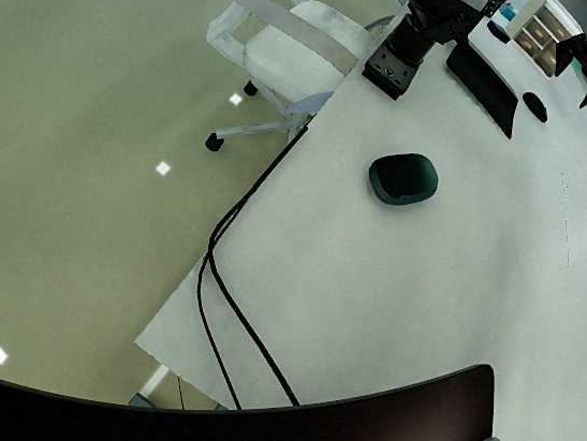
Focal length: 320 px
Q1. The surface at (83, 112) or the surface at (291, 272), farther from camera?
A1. surface at (83, 112)

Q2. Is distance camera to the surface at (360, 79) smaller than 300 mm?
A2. no

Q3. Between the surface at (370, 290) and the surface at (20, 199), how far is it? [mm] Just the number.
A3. 1116

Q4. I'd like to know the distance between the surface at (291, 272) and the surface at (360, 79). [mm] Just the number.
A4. 294

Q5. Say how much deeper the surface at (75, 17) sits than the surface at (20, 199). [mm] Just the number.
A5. 300

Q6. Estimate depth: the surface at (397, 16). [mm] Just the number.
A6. 554

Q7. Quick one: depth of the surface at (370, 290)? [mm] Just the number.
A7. 309

